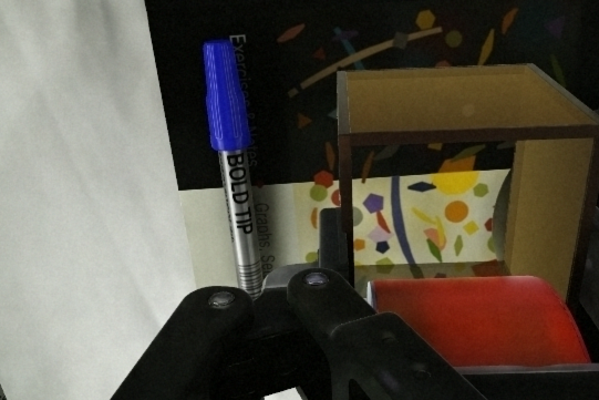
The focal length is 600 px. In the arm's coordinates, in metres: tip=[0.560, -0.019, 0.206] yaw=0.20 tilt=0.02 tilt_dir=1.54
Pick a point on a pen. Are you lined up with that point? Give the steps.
Pen: at (225, 114)
Going straight down, the gripper lands at: (395, 111)
Gap right in the image: about -0.083 m
Gap up in the image: about 0.006 m
Image right, in the arm's axes = (cos(yaw), sin(yaw)) = (cos(0.20), sin(0.20)) = (0.980, 0.199)
Image up, in the arm's axes = (-sin(yaw), cos(yaw)) = (-0.199, 0.980)
Move = gap right * image right + gap up * image up = -0.083 * (0.980, 0.199) + 0.006 * (-0.199, 0.980) = (-0.083, -0.011) m
Goal = tip + move = (0.560, -0.019) + (-0.083, -0.011) = (0.477, -0.030) m
Length of the move = sqrt((-0.083)^2 + (-0.011)^2) = 0.084 m
Lined up (within 0.02 m)? 0.084 >= 0.02, so no
